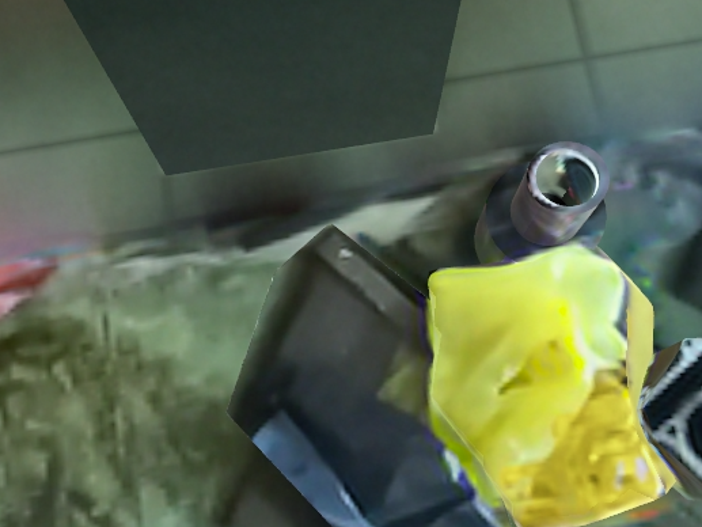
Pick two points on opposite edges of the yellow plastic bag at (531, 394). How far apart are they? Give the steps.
Actual size ≈ 16.6 cm
Endpoints: (438, 409), (643, 378)
Apparent size = √((643 - 438)² + (409 - 378)²) = 207 px
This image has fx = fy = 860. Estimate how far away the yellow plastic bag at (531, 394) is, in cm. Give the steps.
Distance = focal length × actual size / apparent size = 860 × 16.6 / 207 = 69.0 cm
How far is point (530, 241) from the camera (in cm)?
65.8
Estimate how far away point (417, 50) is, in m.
0.64
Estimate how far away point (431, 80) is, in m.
0.68
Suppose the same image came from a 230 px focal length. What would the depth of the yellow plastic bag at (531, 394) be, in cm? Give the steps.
Distance = focal length × actual size / apparent size = 230 × 16.6 / 207 = 18.4 cm
